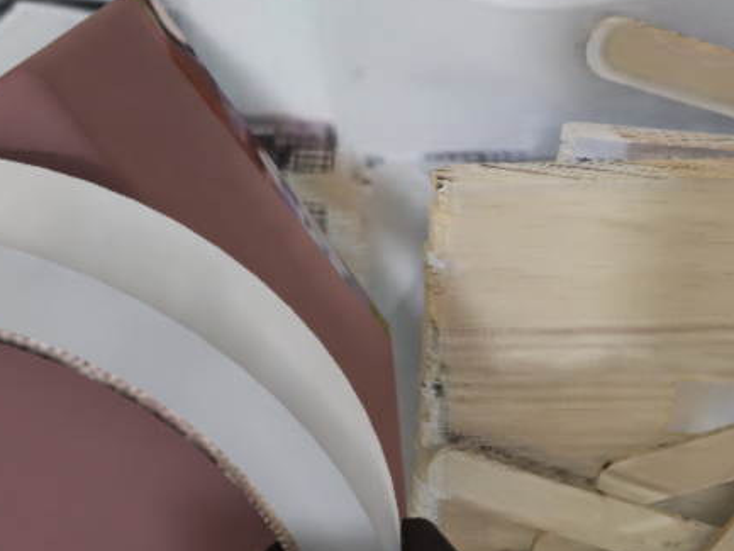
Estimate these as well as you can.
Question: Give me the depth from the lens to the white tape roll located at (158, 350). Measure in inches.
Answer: 3.3 inches

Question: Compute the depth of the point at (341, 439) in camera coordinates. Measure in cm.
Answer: 9.3 centimetres

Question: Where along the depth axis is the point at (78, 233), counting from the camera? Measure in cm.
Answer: 8.5 centimetres

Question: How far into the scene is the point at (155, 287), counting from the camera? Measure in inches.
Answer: 3.3 inches

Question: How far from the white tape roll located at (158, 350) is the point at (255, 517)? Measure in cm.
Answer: 4.8 centimetres

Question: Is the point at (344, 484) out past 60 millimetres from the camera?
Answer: Yes

